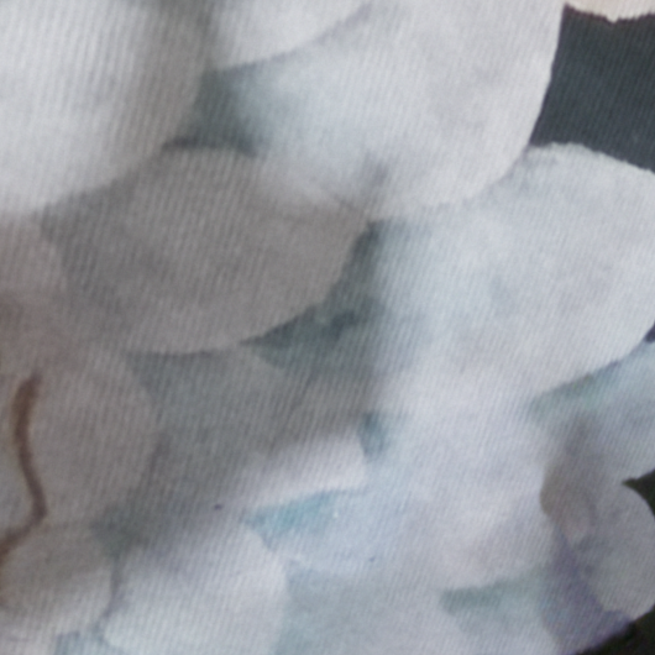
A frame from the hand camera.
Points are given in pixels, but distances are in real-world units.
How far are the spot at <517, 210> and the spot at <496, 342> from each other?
~1.4 inches
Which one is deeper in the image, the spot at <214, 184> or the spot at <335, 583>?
the spot at <335, 583>
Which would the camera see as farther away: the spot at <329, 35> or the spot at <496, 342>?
the spot at <496, 342>
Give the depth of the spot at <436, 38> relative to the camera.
~10.3 inches
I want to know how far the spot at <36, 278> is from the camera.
~8.9 inches
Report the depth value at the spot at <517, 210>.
~11.1 inches
